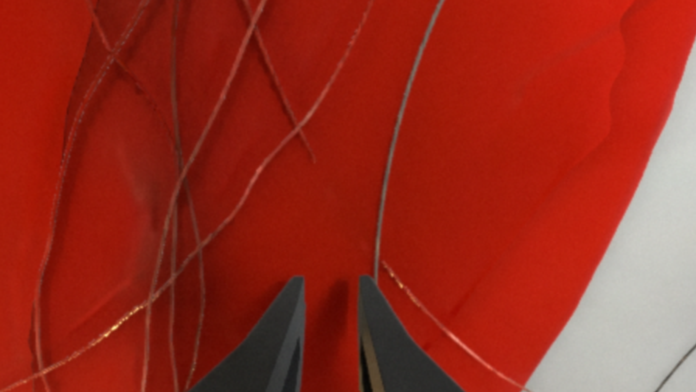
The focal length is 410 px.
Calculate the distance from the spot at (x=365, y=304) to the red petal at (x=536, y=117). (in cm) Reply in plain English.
roughly 6.5 cm

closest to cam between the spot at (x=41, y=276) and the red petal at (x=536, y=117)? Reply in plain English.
The red petal at (x=536, y=117), I think.

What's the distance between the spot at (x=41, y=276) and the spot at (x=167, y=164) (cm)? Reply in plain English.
Around 5.2 cm.

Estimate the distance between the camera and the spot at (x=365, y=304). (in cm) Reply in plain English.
The spot at (x=365, y=304) sits about 9.2 cm away.

